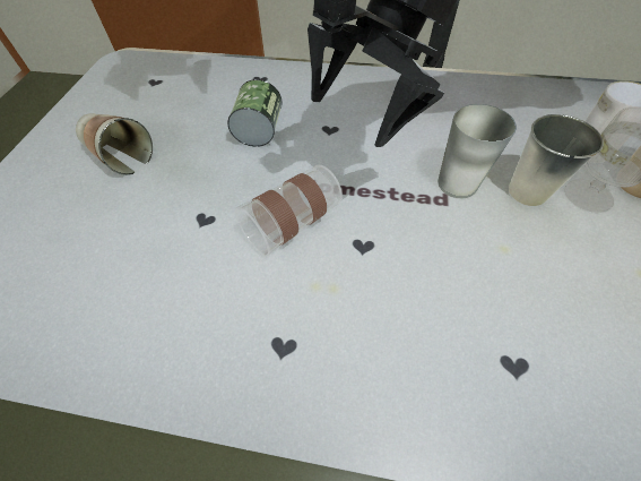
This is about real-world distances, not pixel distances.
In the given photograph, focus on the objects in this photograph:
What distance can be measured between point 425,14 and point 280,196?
234mm

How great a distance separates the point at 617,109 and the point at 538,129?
4.49 inches

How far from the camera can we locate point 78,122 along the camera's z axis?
54.8 centimetres

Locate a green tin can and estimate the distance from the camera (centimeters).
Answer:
[258, 121], 55.4 centimeters

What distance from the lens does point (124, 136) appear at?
0.587m

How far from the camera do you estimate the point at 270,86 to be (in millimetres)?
580

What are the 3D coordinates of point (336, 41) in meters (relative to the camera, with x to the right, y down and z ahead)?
(0.016, -0.216, 0.394)

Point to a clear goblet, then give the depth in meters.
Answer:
(633, 130), 0.471 meters

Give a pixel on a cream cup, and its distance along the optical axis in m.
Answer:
[133,135], 0.575 m

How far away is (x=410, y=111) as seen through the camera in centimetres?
37.6

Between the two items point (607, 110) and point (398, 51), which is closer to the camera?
point (398, 51)

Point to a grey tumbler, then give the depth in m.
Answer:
(485, 138), 0.500 m

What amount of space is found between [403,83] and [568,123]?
28.4cm

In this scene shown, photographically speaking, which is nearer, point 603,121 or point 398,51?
point 398,51

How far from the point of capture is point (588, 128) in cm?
45.9

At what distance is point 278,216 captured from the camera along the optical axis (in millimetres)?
429

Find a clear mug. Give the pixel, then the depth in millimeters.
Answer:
(291, 204), 441 millimeters

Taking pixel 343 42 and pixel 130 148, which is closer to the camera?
pixel 343 42

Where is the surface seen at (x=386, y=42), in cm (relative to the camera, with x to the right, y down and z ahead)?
(5.9, -18.0, 33.0)

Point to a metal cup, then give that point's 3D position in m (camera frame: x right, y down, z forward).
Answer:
(562, 144), at (0.321, -0.128, 0.490)

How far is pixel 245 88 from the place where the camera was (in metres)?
0.570

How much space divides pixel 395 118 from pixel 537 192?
0.261 meters

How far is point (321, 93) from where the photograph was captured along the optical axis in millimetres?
427
